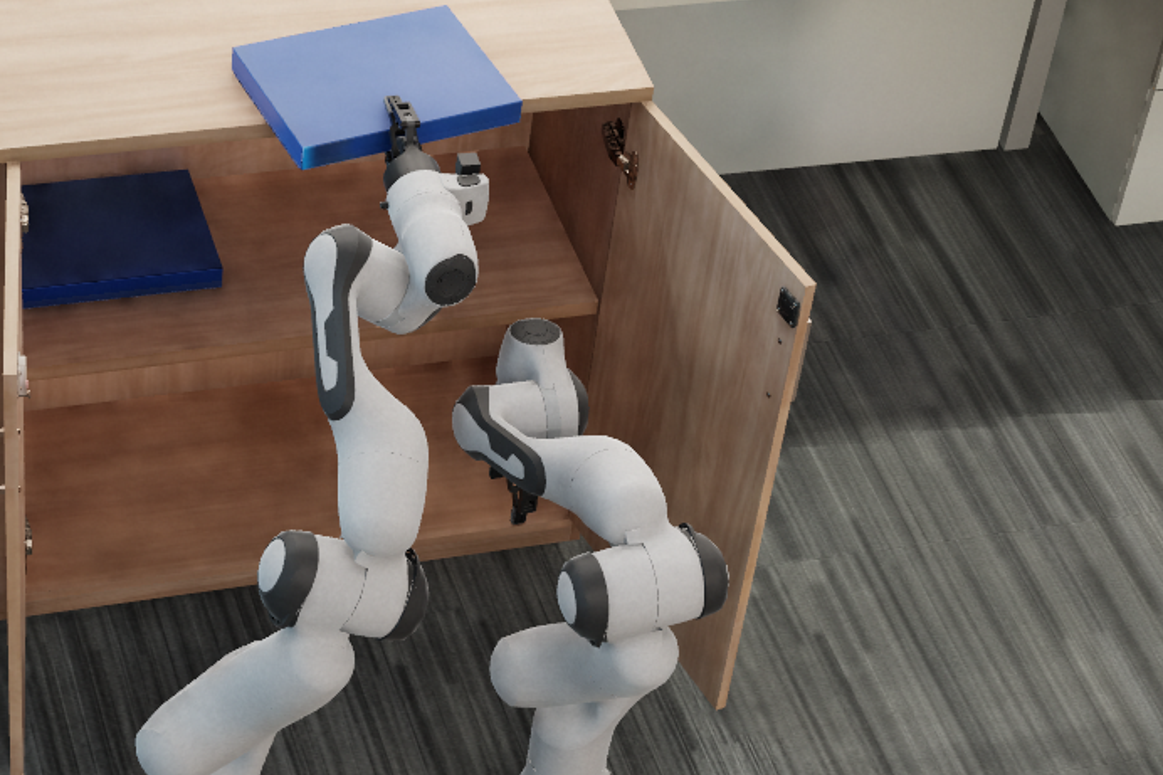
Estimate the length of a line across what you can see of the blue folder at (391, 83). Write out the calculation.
Actual size ≈ 32.7 cm
Opposite edges: (258, 110), (492, 63)
Apparent size = √((492 − 258)² + (110 − 63)²) = 239 px
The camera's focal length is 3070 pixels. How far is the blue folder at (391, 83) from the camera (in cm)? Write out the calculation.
Distance from the camera = focal length × actual size / apparent size = 3070 × 32.7 / 239 = 420.0 cm
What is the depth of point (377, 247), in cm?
384.5
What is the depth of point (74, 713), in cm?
443.2
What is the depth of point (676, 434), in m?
4.400
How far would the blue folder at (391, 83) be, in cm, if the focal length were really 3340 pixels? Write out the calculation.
Distance from the camera = focal length × actual size / apparent size = 3340 × 32.7 / 239 = 457.0 cm
